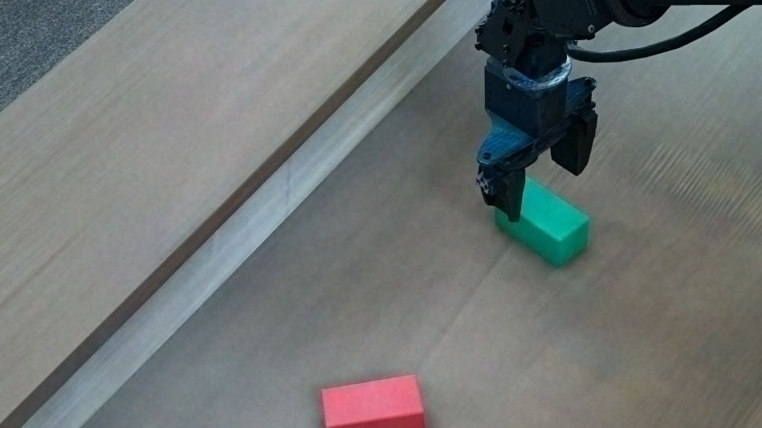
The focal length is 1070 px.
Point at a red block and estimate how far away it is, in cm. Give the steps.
Position in the image: (384, 418)
Edge pixels: (324, 421), (422, 405)
Apparent span = sqrt((422 - 324)^2 + (421 - 405)^2) = 99 px
Real span: about 6.1 cm
Distance = focal length * real span / apparent span = 1070 * 6.1 / 99 = 65.9 cm
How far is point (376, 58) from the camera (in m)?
0.725
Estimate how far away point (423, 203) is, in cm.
80.5
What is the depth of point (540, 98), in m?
0.656
